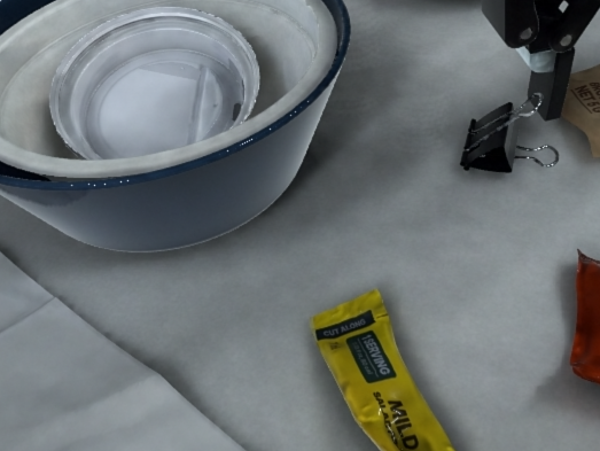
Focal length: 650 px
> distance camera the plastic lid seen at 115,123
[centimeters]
30 cm
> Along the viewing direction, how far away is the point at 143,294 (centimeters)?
26 cm
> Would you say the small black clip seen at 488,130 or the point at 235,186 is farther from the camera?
the small black clip seen at 488,130
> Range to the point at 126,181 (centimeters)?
21 cm
